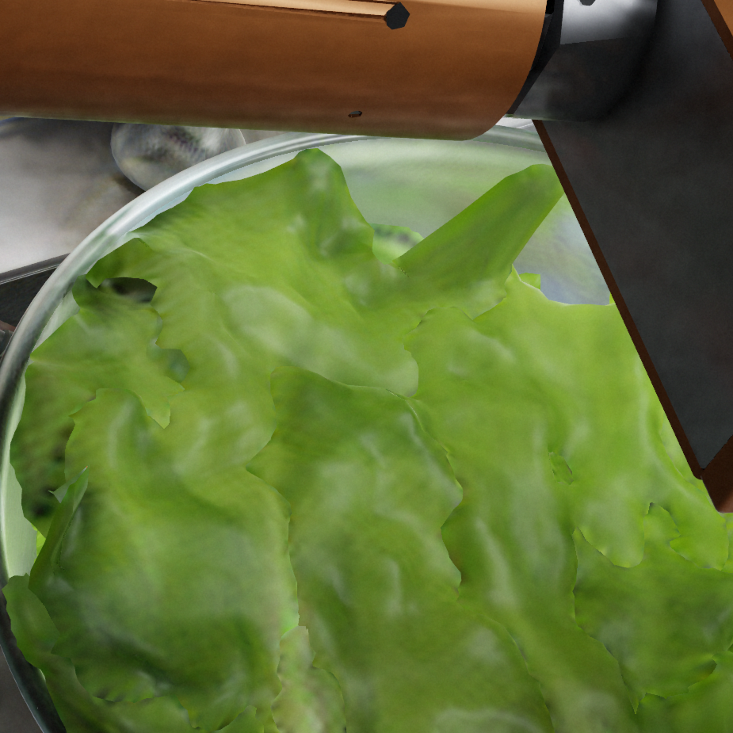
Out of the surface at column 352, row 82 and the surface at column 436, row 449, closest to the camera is the surface at column 352, row 82.
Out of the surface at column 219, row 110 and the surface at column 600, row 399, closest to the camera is the surface at column 219, row 110.
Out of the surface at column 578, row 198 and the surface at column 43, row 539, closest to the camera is the surface at column 578, row 198.
